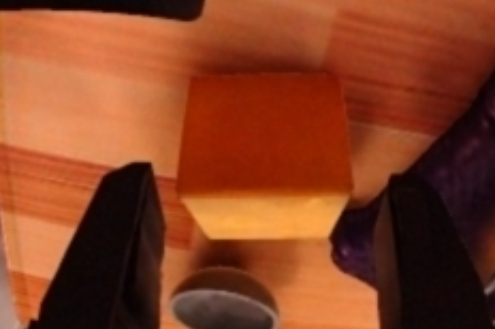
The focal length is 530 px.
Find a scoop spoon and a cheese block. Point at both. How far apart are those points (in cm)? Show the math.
Scoop spoon: at (227, 317), depth: about 17.6 cm
Cheese block: at (240, 152), depth: about 11.6 cm
Gap across the image: about 6.6 cm
Depth gap = 17.6 - 11.6 = 6.0 cm
Straight-line distance = sqrt(gap across the image^2 + depth gap^2) = sqrt(6.6^2 + 6.0^2) = 8.9 cm
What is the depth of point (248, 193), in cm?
11.2
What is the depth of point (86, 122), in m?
0.143
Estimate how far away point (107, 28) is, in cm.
12.9
